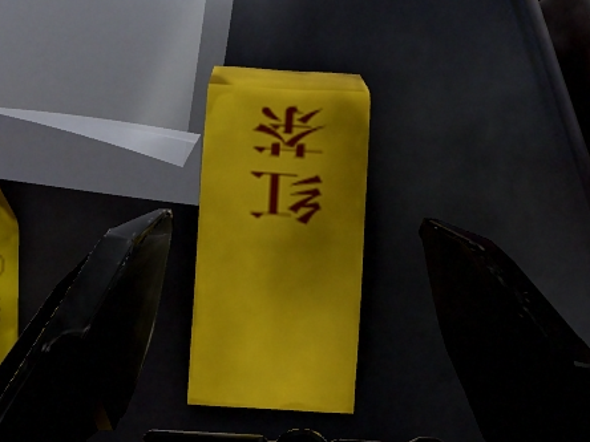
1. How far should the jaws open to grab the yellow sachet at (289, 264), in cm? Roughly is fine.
About 6 centimetres, judging by the image.
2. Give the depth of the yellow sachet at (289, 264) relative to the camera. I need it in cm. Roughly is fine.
13 centimetres, roughly.
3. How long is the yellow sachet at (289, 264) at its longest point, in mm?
Looks like 119 millimetres.
